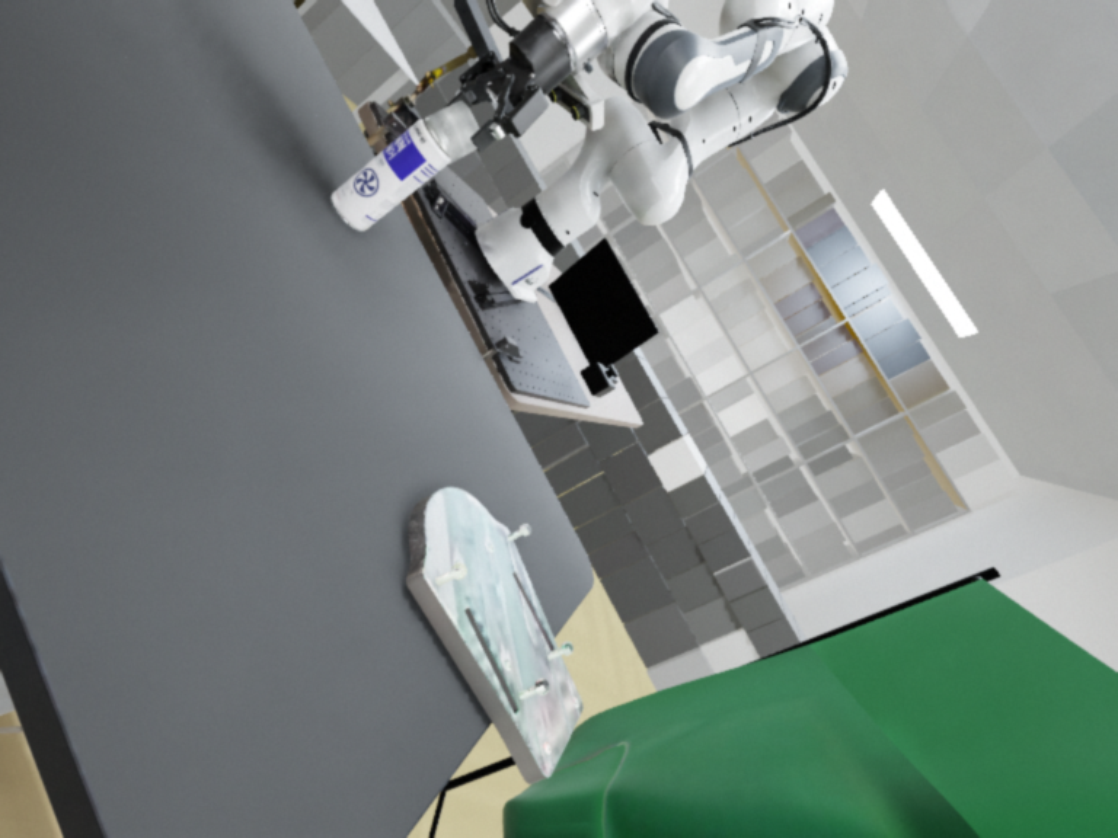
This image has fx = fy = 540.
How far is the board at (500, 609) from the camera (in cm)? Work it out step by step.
Physical span ≈ 27.5 cm
Opposite edges: (431, 494), (573, 730)
Apparent span = √((573 - 431)² + (730 - 494)²) = 275 px
Distance = focal length · physical span / apparent span = 540 · 27.5 / 275 = 54.0 cm
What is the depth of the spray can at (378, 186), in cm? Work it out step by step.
Physical span ≈ 17.3 cm
Opposite edges: (341, 219), (440, 135)
Apparent span = √((440 - 341)² + (219 - 135)²) = 130 px
Distance = focal length · physical span / apparent span = 540 · 17.3 / 130 = 71.9 cm
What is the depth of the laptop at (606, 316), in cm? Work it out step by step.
Physical span ≈ 33.7 cm
Opposite edges: (575, 261), (627, 353)
Apparent span = √((627 - 575)² + (353 - 261)²) = 106 px
Distance = focal length · physical span / apparent span = 540 · 33.7 / 106 = 171.7 cm
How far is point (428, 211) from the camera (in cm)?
100.8
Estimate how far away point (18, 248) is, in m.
0.329
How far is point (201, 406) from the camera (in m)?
0.384
